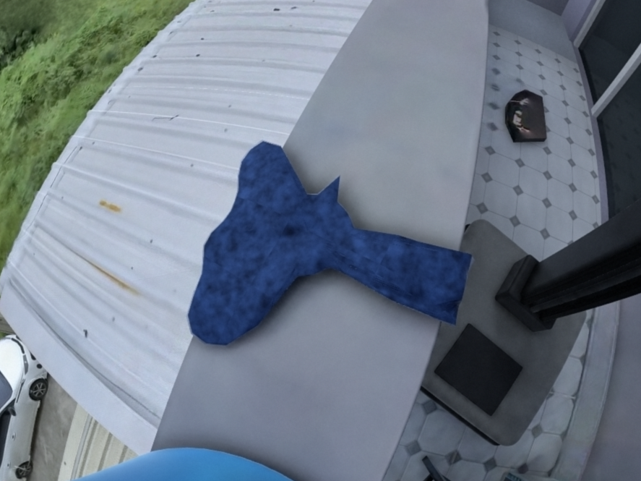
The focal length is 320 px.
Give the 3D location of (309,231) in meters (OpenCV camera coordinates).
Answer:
(-0.005, -0.004, 0.141)

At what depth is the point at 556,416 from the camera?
764 millimetres

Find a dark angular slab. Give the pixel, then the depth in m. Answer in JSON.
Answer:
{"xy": [530, 124], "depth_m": 1.133}

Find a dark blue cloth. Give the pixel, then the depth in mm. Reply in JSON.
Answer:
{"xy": [272, 195], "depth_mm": 146}

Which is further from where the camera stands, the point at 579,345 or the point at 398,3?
the point at 579,345

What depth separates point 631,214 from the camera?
34.3 cm

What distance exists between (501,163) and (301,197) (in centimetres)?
122.1

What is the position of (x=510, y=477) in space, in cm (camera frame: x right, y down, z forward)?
(59.0, 73.9, 69.5)

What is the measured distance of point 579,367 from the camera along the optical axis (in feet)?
2.665

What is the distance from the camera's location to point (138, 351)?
1.066 meters

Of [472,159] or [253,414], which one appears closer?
[253,414]

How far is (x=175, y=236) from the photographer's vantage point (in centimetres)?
123.0

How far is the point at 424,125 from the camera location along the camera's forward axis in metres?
0.168

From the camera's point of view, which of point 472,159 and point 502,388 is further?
point 502,388

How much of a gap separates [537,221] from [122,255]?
5.537 feet

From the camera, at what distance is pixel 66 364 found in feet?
3.491

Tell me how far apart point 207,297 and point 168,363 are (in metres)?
1.115

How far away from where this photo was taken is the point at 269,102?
1436 mm

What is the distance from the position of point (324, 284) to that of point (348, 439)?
0.068 metres
